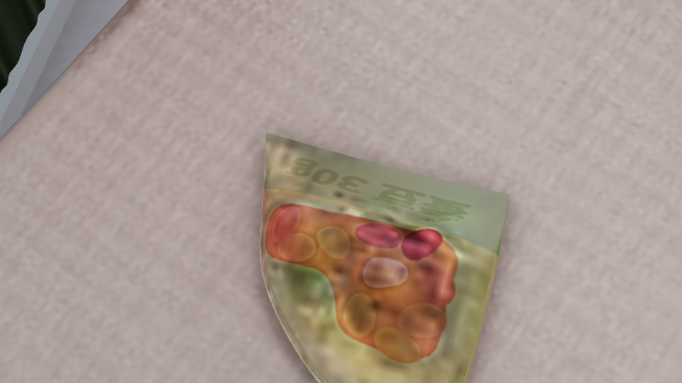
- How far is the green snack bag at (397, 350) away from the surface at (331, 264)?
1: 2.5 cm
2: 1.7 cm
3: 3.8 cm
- 3
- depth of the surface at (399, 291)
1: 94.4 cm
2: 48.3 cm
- 2
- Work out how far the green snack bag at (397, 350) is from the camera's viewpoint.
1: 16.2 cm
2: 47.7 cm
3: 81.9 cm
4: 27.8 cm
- 2
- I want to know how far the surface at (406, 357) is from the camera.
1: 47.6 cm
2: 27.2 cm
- 1
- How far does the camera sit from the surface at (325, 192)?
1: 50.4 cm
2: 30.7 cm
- 1
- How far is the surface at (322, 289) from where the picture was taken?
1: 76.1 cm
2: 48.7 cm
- 2
